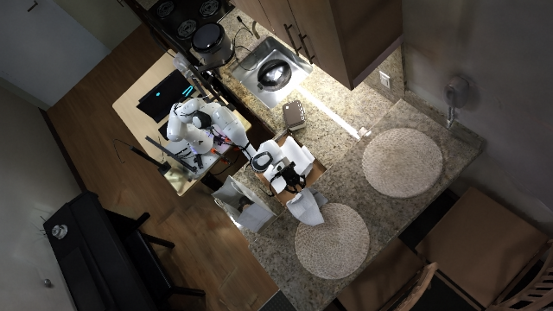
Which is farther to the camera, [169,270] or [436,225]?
[169,270]

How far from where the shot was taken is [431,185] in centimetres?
179.5

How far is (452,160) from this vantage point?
181.4cm

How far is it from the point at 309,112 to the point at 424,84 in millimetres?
764

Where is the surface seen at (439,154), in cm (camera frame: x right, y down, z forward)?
(81.6, -0.6, 184.2)

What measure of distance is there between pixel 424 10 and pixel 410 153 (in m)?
0.764

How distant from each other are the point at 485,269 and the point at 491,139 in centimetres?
68.1

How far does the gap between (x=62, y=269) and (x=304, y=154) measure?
185.8 cm

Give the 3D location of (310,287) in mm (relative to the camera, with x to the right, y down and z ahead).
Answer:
(167, 644, 1798)

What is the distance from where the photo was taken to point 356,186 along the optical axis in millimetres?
1922

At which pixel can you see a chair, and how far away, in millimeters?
[486, 230], 1918 millimeters

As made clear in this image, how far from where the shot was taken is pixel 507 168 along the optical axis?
68.23 inches

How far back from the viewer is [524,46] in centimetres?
111.4

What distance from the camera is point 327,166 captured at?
2.147 metres

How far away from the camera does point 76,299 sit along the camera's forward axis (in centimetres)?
240.2

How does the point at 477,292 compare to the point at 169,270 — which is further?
the point at 169,270

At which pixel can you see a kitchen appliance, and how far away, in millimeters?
[222, 48], 2612 millimeters

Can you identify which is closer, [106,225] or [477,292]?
[477,292]

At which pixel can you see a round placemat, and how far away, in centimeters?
(340, 257), 180.3 centimeters

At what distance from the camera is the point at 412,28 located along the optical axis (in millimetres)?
1496
